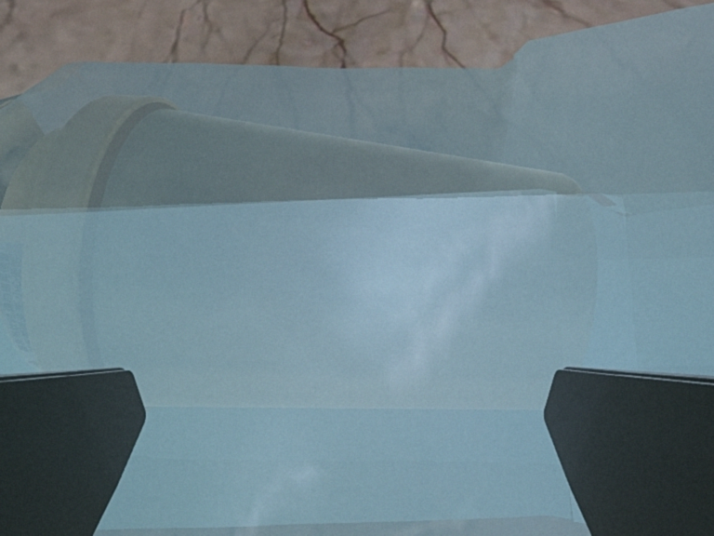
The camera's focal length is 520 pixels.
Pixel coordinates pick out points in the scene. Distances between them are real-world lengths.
The segment joining the spot at x=149, y=52 and the spot at x=633, y=418 has a length of 27.9 centimeters.
By my estimate, the spot at x=633, y=418 is 6.2 centimeters from the camera.
The spot at x=615, y=505 appears at a camera distance of 6.7 centimeters.
When the spot at x=339, y=5 and the spot at x=69, y=447 are compared by distance to the camera, the closer is the spot at x=69, y=447.
The distance separating the spot at x=587, y=14 and the spot at x=69, y=447 is roughly 27.6 centimeters.
In this image, the depth of the spot at x=149, y=52 is roughly 26.6 centimeters.
The distance between the lens and the spot at x=587, y=14 is 24.9 centimeters.
